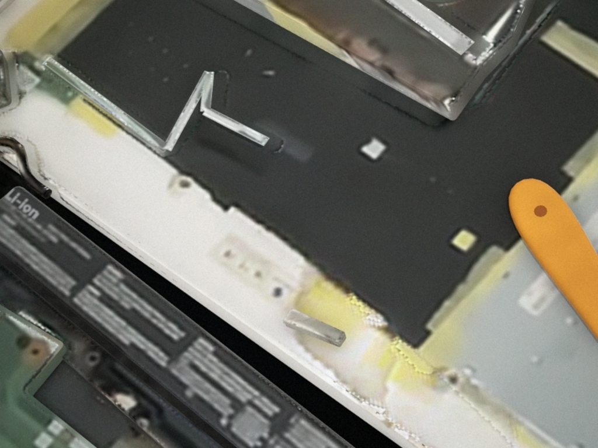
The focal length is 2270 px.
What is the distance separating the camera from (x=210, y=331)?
30.98 inches

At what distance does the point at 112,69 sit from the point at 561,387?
213 millimetres

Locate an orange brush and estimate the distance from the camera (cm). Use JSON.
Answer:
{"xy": [553, 217], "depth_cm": 77.1}

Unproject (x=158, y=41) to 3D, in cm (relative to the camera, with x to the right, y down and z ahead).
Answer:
(-5.2, -6.8, 84.3)

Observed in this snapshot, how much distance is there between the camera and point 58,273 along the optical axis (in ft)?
2.584

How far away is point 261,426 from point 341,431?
31 mm

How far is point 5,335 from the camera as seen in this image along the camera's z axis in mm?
782

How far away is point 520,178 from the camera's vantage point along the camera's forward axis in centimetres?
78.9

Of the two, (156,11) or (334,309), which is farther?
(156,11)

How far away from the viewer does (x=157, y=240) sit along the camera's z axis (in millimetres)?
799

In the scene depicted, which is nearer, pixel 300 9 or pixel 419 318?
pixel 419 318

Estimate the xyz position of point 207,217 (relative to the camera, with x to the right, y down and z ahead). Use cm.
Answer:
(-3.2, -0.2, 80.1)

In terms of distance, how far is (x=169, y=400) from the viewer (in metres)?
0.767

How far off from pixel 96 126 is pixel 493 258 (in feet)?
0.517

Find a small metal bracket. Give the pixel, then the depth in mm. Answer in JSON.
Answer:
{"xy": [310, 323], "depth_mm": 768}

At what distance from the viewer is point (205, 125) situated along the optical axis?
821mm

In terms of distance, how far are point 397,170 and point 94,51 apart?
129mm

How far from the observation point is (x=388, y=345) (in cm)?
76.4

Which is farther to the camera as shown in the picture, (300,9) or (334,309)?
(300,9)
